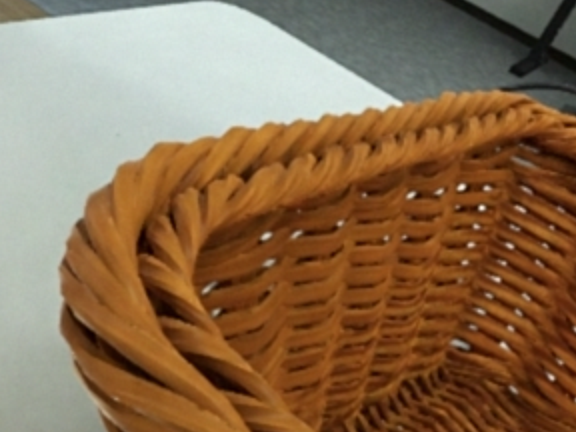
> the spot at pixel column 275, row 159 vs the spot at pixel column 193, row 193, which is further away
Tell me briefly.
The spot at pixel column 275, row 159 is deeper.
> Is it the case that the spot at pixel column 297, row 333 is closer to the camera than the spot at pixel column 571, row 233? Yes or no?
yes
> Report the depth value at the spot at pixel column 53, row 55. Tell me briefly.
The depth is 330 mm.
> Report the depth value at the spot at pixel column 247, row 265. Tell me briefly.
It's 134 mm away.
